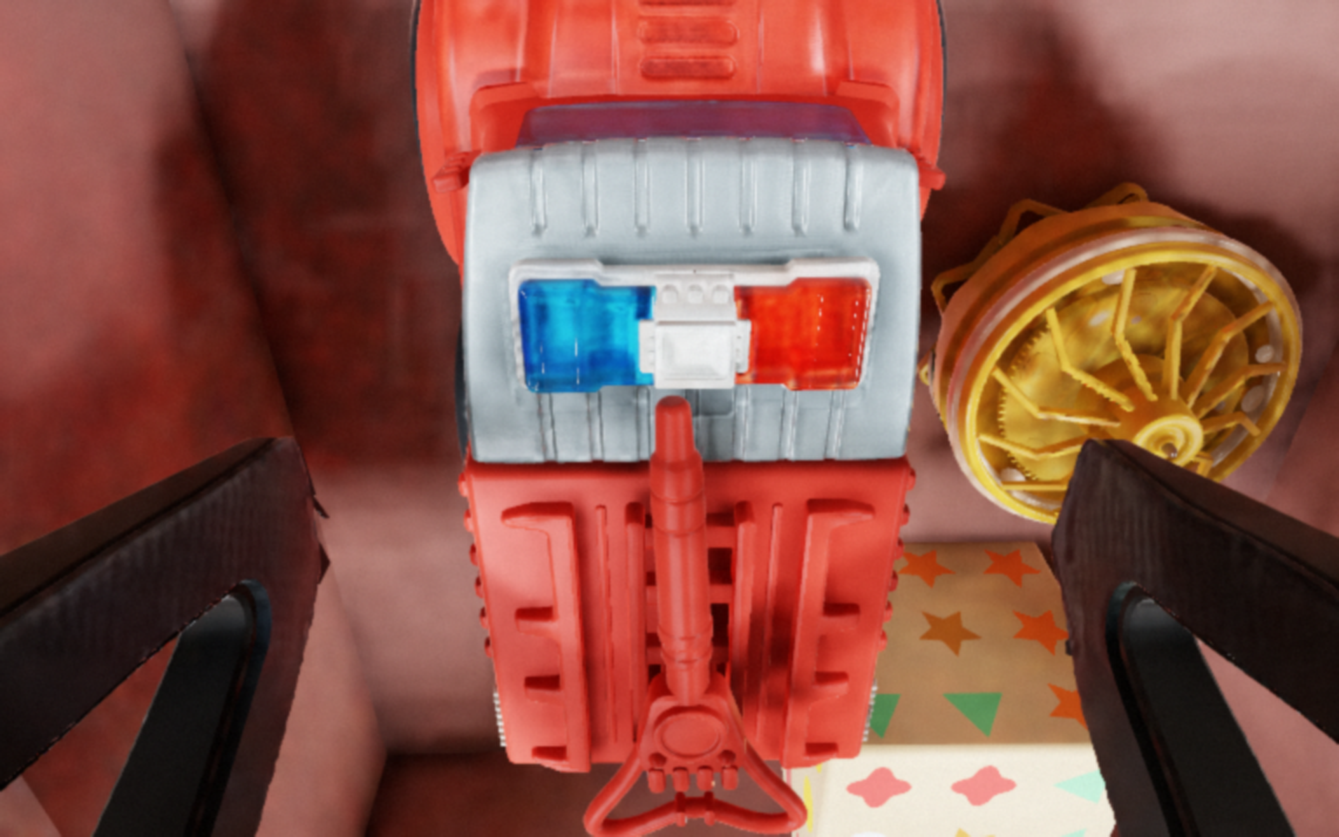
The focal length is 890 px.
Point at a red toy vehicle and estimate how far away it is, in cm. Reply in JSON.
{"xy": [616, 236], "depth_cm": 7.2}
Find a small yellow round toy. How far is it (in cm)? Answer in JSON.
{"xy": [1102, 335], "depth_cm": 12.6}
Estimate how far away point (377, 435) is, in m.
0.161
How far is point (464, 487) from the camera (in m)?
0.087
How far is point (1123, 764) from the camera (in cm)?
7.5
